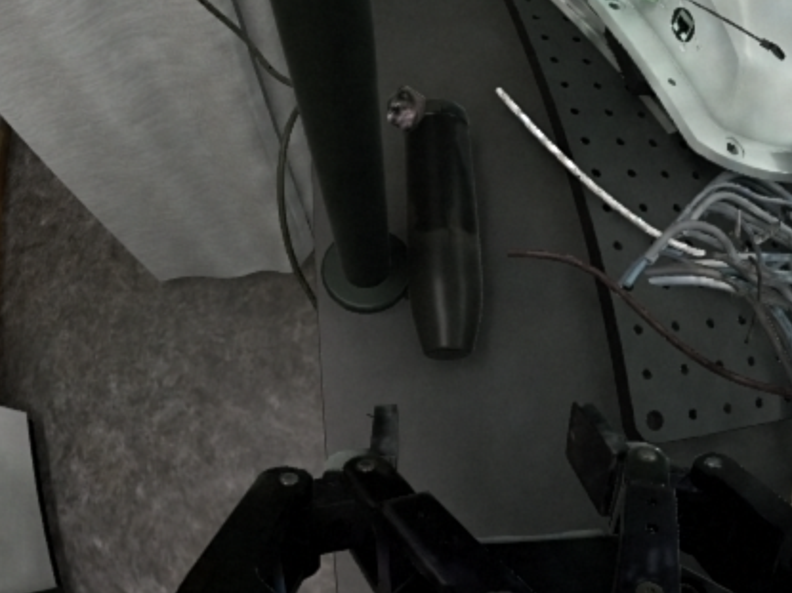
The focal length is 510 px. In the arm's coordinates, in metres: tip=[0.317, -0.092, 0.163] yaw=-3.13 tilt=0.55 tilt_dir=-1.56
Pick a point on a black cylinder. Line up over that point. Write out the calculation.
Black cylinder: pixel (451, 206)
Going straight down, the gripper lands at: (452, 442)
Offset right in the image ≈ -0.001 m
Offset up in the image ≈ 0.116 m
Image right, in the arm's axes = (cos(yaw), sin(yaw)) = (cos(-3.13), sin(-3.13)) = (-1.000, -0.012)
Image up, in the arm's axes = (-sin(yaw), cos(yaw)) = (0.012, -1.000)
Move = offset right × image right + offset up × image up = -0.001 × (-1.000, -0.012) + 0.116 × (0.012, -1.000) = (0.002, -0.116) m
New position = tip + move = (0.317, -0.092) + (0.002, -0.116) = (0.319, -0.208) m
Distance to move = √(0.002² + (-0.116)²) = 0.116 m
Lined up before the move (within 0.02 m)? 0.116 ≥ 0.02, so no
